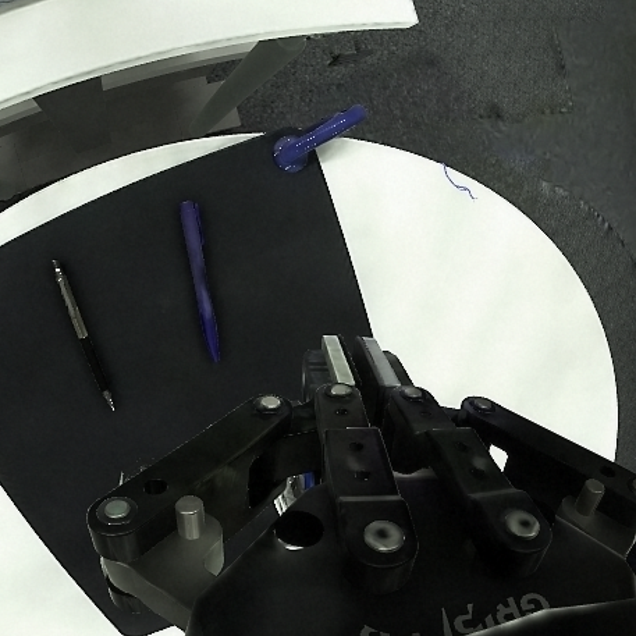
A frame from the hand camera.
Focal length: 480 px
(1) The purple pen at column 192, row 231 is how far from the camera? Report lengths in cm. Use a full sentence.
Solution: The purple pen at column 192, row 231 has a depth from the camera of 35.1 centimeters.
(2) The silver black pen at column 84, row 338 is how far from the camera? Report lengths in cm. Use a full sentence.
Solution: The silver black pen at column 84, row 338 has a depth from the camera of 33.9 centimeters.
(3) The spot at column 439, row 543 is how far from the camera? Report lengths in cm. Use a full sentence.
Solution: The spot at column 439, row 543 has a depth from the camera of 7.6 centimeters.
